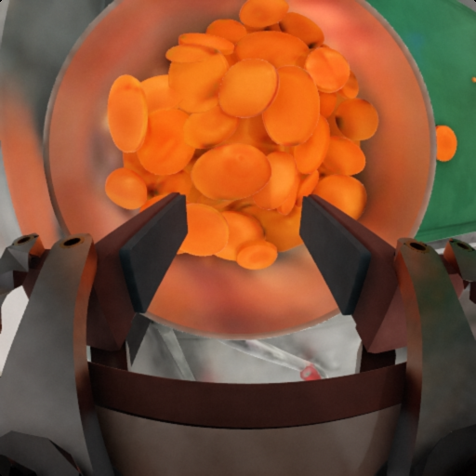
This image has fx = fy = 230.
Weighing the carrot slice located at [234, 176] against the surface at [365, 63], the one closer to the hand is the carrot slice located at [234, 176].
The surface at [378, 194] lies ahead of the gripper tips, along the gripper axis, by 3.4 cm.
Measured from the fingertips, the surface at [398, 180] is 10.3 cm away.
The side of the gripper that the surface at [378, 194] is on is the right.
The up/down move of the end effector in its own frame that lines it up with the surface at [378, 194] is 0.5 cm up.
